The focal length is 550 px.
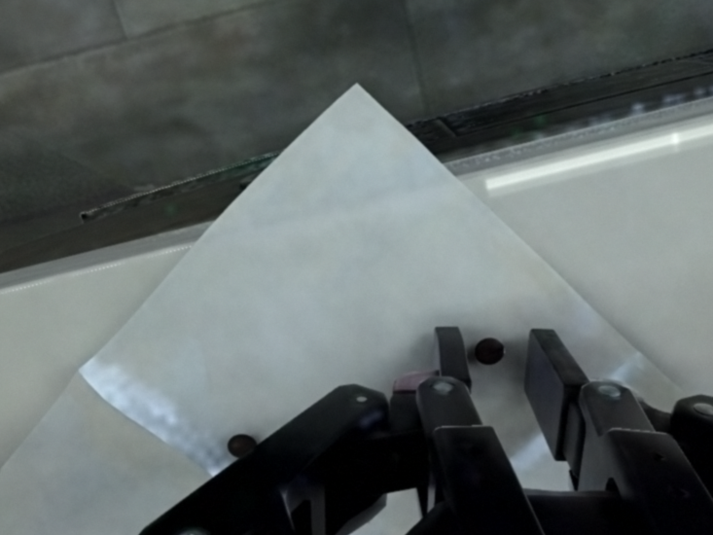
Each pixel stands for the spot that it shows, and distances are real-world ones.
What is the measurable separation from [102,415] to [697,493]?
166mm

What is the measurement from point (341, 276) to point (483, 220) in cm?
4.6

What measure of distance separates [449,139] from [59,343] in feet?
0.526

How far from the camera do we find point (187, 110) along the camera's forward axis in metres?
0.992

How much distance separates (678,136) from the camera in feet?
0.513

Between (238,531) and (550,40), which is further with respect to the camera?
(550,40)

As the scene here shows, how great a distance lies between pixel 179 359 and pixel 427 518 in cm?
11.1

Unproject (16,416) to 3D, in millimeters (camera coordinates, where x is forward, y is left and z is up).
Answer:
(185, 110, -49)

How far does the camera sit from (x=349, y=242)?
0.541 ft

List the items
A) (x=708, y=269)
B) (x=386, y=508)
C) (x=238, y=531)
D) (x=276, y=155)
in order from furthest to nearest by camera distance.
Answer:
(x=276, y=155) > (x=386, y=508) > (x=708, y=269) > (x=238, y=531)

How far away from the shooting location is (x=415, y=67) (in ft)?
3.160

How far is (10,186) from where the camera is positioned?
103.4cm

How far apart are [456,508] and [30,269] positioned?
0.180 metres

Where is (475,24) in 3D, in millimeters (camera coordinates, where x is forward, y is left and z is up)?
(943, -204, 413)

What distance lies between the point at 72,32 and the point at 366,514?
1066 mm

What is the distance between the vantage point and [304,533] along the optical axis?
4.07 inches

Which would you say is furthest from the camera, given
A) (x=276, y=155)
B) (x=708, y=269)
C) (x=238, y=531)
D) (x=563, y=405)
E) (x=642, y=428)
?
(x=276, y=155)

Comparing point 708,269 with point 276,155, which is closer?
point 708,269

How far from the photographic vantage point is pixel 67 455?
0.608 feet

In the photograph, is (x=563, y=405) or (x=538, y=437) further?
(x=538, y=437)

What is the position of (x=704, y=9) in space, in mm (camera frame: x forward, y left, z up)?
(926, -598, 442)

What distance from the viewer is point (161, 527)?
0.083 m

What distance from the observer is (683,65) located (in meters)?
0.245
